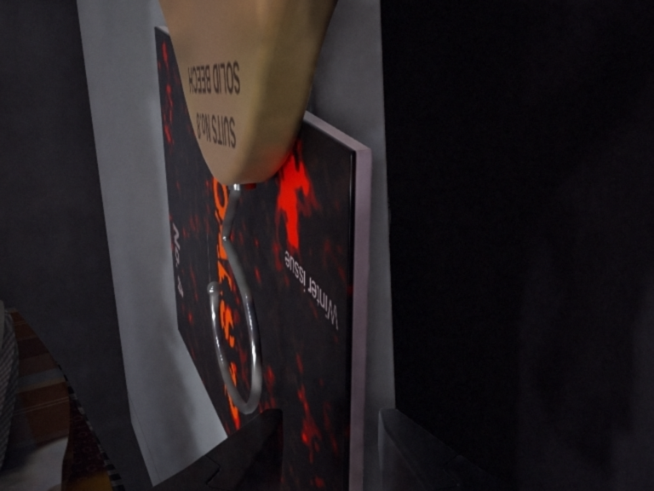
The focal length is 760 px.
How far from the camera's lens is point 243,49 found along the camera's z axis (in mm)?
155

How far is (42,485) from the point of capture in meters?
0.345

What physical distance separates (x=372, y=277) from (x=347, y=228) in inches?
1.62

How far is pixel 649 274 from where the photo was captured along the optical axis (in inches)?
9.01

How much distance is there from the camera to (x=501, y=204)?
306mm

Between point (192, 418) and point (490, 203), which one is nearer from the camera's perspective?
point (490, 203)

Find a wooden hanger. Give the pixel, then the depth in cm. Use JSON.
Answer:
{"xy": [243, 137], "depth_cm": 16.3}

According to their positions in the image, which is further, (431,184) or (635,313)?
(431,184)

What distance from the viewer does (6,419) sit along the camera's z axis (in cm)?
39.9

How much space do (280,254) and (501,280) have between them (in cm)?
14.4

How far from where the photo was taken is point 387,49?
14.71 inches

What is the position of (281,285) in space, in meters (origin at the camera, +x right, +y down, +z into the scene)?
(-0.012, 0.010, 0.196)

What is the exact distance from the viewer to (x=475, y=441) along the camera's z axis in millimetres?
340

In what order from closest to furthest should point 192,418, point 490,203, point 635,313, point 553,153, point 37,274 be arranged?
point 635,313, point 553,153, point 490,203, point 192,418, point 37,274

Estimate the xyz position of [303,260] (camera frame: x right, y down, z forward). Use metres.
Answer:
(-0.005, 0.003, 0.177)

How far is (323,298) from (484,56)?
0.163m

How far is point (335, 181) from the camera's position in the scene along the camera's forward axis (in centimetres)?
15.1

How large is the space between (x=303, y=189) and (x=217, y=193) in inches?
3.35
